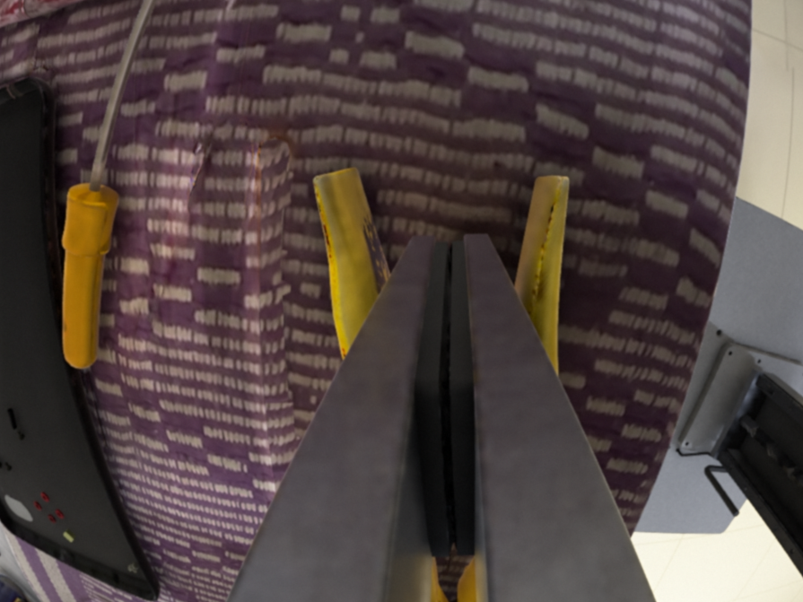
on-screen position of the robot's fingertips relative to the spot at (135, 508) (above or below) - above
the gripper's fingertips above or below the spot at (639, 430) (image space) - above
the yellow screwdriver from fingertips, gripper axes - 9.6 centimeters left, 0.3 centimeters up and 0.8 centimeters forward
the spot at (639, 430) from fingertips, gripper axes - 5.2 centimeters right, 4.5 centimeters down and 1.7 centimeters forward
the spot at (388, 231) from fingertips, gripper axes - 1.4 centimeters left, 0.8 centimeters up and 2.2 centimeters forward
